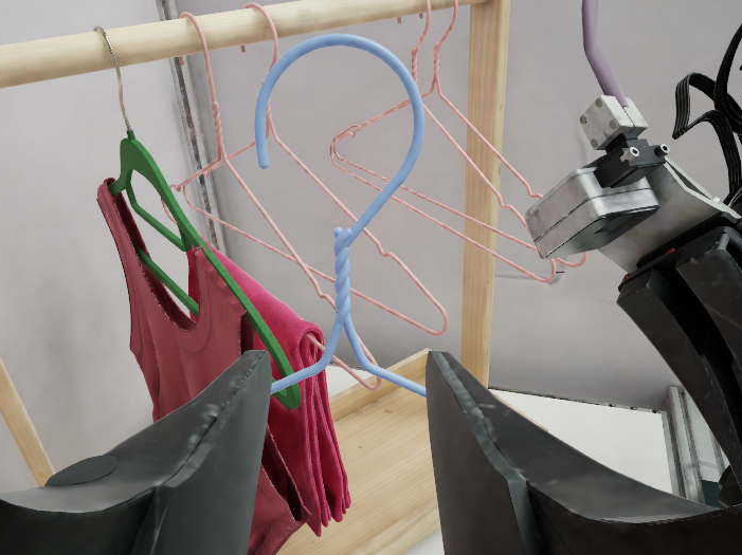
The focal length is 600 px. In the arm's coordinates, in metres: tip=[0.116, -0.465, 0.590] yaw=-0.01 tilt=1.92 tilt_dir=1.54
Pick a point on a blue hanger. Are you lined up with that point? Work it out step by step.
Blue hanger: at (340, 289)
Spot straight below the gripper: below the picture
Offset right in the picture ≈ -0.004 m
Offset up in the picture ≈ 0.055 m
Picture right, in the arm's axes = (cos(yaw), sin(yaw)) = (cos(-0.01), sin(-0.01)) = (1.000, -0.010)
Picture up, in the arm's axes = (-sin(yaw), cos(yaw)) = (0.010, 1.000)
Move = offset right × picture right + offset up × picture up = -0.004 × (1.000, -0.010) + 0.055 × (0.010, 1.000) = (-0.003, 0.055) m
New position = tip + move = (0.116, -0.465) + (-0.003, 0.055) = (0.113, -0.410) m
Length of the move = √((-0.003)² + 0.055²) = 0.055 m
Lined up (within 0.02 m)? 0.055 ≥ 0.02, so no
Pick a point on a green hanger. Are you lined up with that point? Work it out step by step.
Green hanger: at (188, 235)
Spot straight below the gripper: below the picture
Offset right in the picture ≈ -0.119 m
Offset up in the picture ≈ 0.257 m
Picture right, in the arm's axes = (cos(yaw), sin(yaw)) = (cos(-0.01), sin(-0.01)) = (1.000, -0.010)
Picture up, in the arm's axes = (-sin(yaw), cos(yaw)) = (0.010, 1.000)
Move = offset right × picture right + offset up × picture up = -0.119 × (1.000, -0.010) + 0.257 × (0.010, 1.000) = (-0.116, 0.258) m
New position = tip + move = (0.116, -0.465) + (-0.116, 0.258) = (0.000, -0.207) m
Length of the move = √((-0.116)² + 0.258²) = 0.283 m
Lined up (within 0.02 m)? 0.283 ≥ 0.02, so no
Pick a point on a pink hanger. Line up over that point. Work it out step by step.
Pink hanger: at (234, 172)
Spot straight below the gripper: below the picture
Offset right in the picture ≈ -0.099 m
Offset up in the picture ≈ 0.340 m
Picture right, in the arm's axes = (cos(yaw), sin(yaw)) = (cos(-0.01), sin(-0.01)) = (1.000, -0.010)
Picture up, in the arm's axes = (-sin(yaw), cos(yaw)) = (0.010, 1.000)
Move = offset right × picture right + offset up × picture up = -0.099 × (1.000, -0.010) + 0.340 × (0.010, 1.000) = (-0.096, 0.341) m
New position = tip + move = (0.116, -0.465) + (-0.096, 0.341) = (0.020, -0.124) m
Length of the move = √((-0.096)² + 0.341²) = 0.354 m
Already lined up (within 0.02 m)? 0.354 ≥ 0.02, so no
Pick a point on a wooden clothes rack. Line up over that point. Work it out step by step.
Wooden clothes rack: at (54, 62)
Spot straight below the gripper: below the picture
Offset right in the picture ≈ -0.195 m
Offset up in the picture ≈ 0.301 m
Picture right, in the arm's axes = (cos(yaw), sin(yaw)) = (cos(-0.01), sin(-0.01)) = (1.000, -0.010)
Picture up, in the arm's axes = (-sin(yaw), cos(yaw)) = (0.010, 1.000)
Move = offset right × picture right + offset up × picture up = -0.195 × (1.000, -0.010) + 0.301 × (0.010, 1.000) = (-0.192, 0.303) m
New position = tip + move = (0.116, -0.465) + (-0.192, 0.303) = (-0.076, -0.162) m
Length of the move = √((-0.192)² + 0.303²) = 0.359 m
Already lined up (within 0.02 m)? 0.359 ≥ 0.02, so no
